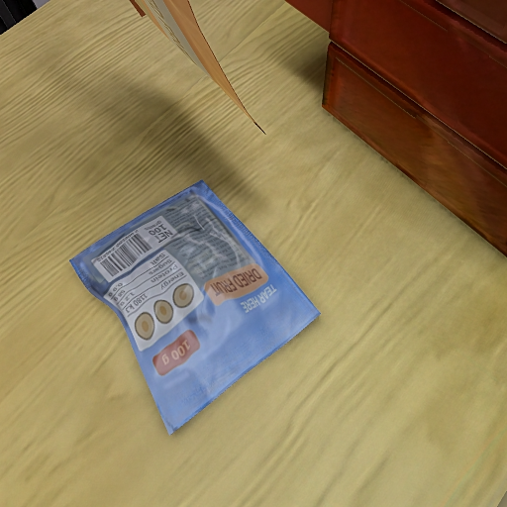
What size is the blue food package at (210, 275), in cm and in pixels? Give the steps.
Actual size ≈ 12.2 cm
Edges: (129, 339), (257, 239)
Apparent size = √((257 - 129)² + (339 - 239)²) = 162 px
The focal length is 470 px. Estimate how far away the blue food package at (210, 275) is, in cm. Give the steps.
Depth = focal length × actual size / apparent size = 470 × 12.2 / 162 = 35.4 cm
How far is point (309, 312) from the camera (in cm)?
34.2
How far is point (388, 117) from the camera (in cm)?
36.3
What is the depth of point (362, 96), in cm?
37.2
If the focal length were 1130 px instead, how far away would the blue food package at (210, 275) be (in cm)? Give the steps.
Depth = focal length × actual size / apparent size = 1130 × 12.2 / 162 = 85.1 cm
